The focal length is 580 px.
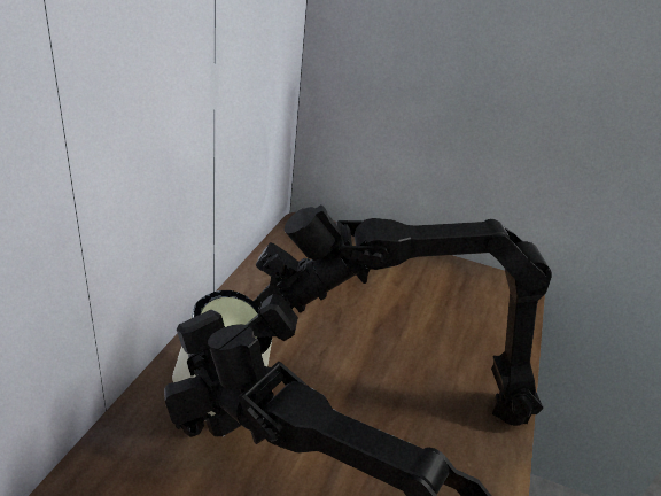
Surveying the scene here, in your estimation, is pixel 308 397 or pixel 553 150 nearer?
pixel 308 397

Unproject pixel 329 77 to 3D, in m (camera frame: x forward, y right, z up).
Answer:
(1.435, -0.001, 0.425)

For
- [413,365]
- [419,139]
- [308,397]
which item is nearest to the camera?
[308,397]

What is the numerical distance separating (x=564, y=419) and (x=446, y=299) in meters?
0.66

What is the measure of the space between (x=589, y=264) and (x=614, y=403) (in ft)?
1.54

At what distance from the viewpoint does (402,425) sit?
1.07 meters

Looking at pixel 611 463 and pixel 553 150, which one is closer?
pixel 553 150

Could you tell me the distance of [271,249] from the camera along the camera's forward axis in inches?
35.21

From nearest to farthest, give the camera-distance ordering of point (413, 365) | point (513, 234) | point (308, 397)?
1. point (308, 397)
2. point (513, 234)
3. point (413, 365)

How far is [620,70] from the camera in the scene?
120.3cm

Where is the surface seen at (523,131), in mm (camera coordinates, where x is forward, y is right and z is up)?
(1336, 450, 271)

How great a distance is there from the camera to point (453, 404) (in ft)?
3.68

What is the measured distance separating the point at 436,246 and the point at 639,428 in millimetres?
1190

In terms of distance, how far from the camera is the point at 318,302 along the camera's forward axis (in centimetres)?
133.4

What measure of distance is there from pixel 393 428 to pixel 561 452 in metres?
1.01

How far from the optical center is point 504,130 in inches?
53.17

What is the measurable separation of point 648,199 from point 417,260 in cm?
56.1

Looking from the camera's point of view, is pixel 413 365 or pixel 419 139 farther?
pixel 419 139

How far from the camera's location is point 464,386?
1166mm

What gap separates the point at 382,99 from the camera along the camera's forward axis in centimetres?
141.6

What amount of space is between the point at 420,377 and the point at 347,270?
0.41m

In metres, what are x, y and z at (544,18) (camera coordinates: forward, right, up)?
(1.203, 0.448, 0.479)

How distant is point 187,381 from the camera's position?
0.79 metres
